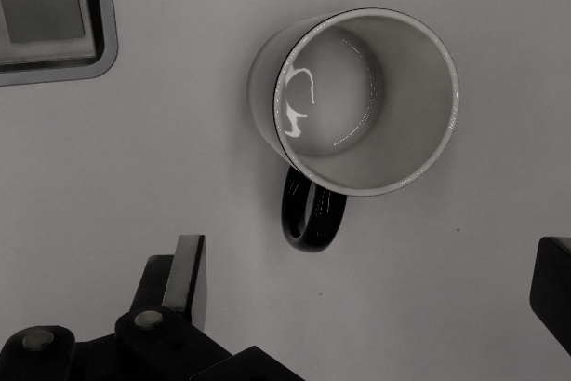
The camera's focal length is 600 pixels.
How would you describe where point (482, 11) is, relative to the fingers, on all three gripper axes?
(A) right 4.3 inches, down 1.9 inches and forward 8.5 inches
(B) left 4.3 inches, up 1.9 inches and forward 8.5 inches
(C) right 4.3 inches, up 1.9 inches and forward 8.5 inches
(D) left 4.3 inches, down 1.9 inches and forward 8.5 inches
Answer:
(C)
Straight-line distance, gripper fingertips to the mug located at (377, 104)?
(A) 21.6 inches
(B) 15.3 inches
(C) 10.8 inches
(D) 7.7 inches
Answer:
(D)
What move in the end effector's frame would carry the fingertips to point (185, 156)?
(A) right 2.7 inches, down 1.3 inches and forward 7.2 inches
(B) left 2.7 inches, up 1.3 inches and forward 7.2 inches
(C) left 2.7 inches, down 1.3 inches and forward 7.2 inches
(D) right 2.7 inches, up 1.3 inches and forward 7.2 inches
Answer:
(C)
